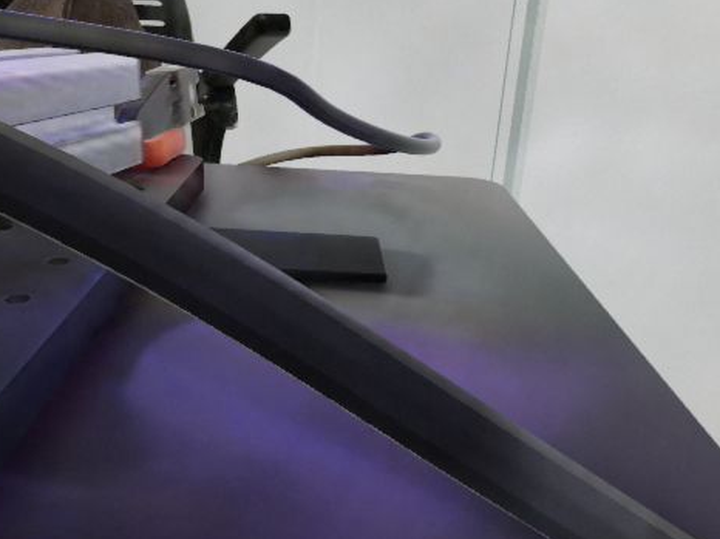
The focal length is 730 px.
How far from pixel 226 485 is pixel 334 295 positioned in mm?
92

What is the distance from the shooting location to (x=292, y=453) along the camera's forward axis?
141 mm

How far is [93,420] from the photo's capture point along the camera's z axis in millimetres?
148

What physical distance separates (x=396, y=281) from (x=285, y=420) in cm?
8.6

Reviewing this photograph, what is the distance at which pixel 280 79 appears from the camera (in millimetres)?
166

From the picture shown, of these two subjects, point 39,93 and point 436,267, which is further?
point 436,267

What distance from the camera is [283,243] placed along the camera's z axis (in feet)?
0.81

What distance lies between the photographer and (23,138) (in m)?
0.09

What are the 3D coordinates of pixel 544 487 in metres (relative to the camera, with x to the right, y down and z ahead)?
(0.024, 0.029, 0.096)

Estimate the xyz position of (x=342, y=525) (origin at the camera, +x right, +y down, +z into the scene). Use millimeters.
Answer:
(-3, 43, 122)

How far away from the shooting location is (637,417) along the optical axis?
0.16m

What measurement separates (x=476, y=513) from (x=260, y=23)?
31.07 inches

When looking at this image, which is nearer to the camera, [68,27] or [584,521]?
[584,521]

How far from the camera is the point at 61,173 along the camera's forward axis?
92mm

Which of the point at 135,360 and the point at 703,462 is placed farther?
the point at 135,360

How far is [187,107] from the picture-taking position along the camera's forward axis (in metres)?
0.36

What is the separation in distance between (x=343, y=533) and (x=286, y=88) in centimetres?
9.9
